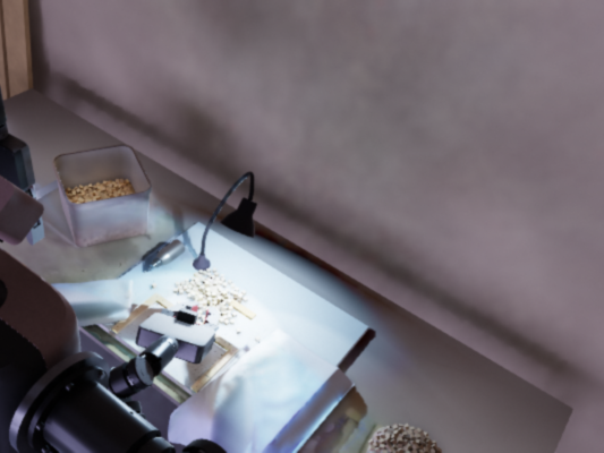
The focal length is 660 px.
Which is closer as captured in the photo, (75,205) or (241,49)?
(75,205)

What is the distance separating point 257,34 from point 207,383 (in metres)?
0.935

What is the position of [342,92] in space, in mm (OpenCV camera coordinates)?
(107, -352, 1732)

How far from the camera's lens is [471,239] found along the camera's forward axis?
173.6 centimetres

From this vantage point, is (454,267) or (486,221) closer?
(486,221)

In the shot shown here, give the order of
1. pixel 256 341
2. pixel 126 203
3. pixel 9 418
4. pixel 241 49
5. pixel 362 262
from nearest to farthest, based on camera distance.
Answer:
pixel 9 418 → pixel 256 341 → pixel 126 203 → pixel 241 49 → pixel 362 262

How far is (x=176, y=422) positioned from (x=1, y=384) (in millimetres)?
635

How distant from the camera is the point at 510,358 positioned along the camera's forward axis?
1867 millimetres

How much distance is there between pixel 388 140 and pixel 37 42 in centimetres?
144.1

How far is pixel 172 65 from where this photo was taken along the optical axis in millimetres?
2048

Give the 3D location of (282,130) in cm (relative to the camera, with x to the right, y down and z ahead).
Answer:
(-5.6, -28.0, 192.3)

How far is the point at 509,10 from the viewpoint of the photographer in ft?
4.547

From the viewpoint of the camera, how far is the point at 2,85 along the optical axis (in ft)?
8.048

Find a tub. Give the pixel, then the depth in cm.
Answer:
[94, 185], 189.0 cm

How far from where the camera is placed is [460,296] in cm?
185.6

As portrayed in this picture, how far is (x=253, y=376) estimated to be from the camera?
1.492 m

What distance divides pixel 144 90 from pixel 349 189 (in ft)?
2.641

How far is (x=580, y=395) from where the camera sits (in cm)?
179.3
